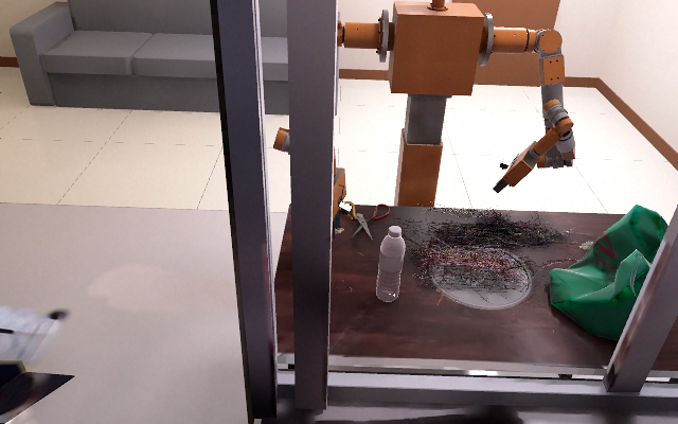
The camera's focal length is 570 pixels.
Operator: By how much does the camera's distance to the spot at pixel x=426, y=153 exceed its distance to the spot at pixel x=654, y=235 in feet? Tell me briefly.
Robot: Close to 1.7 ft.
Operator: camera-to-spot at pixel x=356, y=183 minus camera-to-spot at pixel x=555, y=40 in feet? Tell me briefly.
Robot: Depth difference is 5.7 ft.
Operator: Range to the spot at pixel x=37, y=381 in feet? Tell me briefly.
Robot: About 7.2 ft from the camera.
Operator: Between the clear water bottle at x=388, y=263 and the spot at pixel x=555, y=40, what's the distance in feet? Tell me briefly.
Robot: The distance is about 3.1 ft.
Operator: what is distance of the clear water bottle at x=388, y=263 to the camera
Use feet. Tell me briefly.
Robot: Depth: 4.9 ft.
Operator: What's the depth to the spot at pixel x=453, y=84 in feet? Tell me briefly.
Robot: I'd say 6.1 ft.
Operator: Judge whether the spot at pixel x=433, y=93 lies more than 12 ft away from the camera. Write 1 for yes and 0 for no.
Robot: 0
